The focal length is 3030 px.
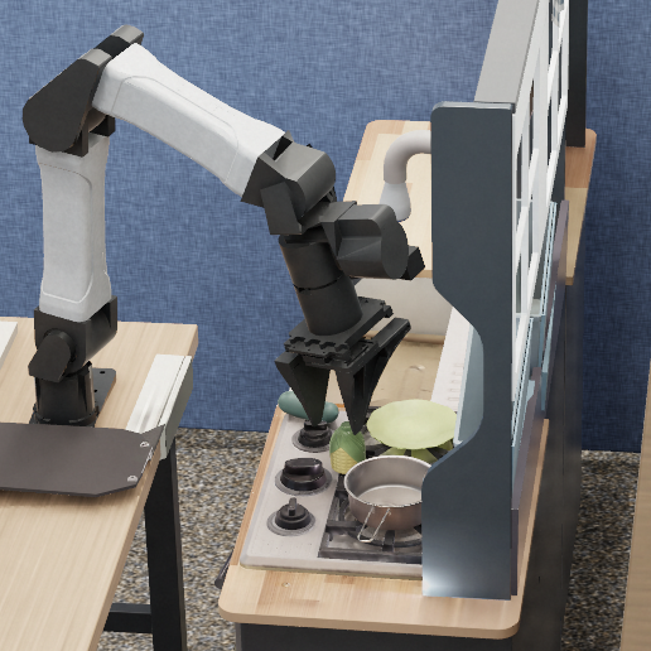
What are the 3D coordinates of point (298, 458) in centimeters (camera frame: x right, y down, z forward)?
(-2.8, 13.6, 308.2)

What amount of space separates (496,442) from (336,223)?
27.2cm

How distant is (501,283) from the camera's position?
2.74 m

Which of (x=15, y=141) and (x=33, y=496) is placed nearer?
(x=33, y=496)

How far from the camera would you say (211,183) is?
3.97m

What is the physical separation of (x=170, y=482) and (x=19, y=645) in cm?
60.8

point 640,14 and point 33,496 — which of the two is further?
point 640,14

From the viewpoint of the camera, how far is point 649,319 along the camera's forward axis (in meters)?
3.98

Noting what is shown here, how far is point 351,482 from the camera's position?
300.5 cm

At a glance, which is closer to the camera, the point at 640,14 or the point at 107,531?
the point at 107,531

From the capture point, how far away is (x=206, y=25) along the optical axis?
12.674ft

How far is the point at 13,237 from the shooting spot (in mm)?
4059

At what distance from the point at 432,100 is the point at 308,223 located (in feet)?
3.15

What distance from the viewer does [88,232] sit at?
3.08 m

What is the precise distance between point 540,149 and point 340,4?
881mm

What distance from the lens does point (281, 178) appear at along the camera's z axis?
114.70 inches

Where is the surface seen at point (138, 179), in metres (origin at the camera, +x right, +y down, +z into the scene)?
(-0.247, -0.192, 3.987)
